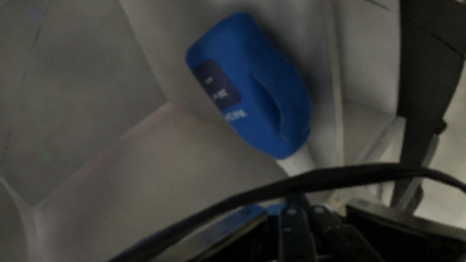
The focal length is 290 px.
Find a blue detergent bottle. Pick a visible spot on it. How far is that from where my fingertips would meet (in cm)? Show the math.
Where the fingertips would meet: pixel (287, 193), depth ≈ 16.9 cm
Blue detergent bottle: pixel (219, 68), depth ≈ 17.4 cm
Forward = object depth - fingertip depth = 17.4 - 16.9 = 0.5 cm
Right of the fingertips ≈ -4.1 cm
Down from the fingertips ≈ -7.8 cm
Total distance = √(forward² + right² + down²) = √(0.5² + (-4.1)² + (-7.8)²) = 8.8 cm
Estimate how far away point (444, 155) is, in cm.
73.0
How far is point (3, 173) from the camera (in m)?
0.283
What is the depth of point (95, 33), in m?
0.305
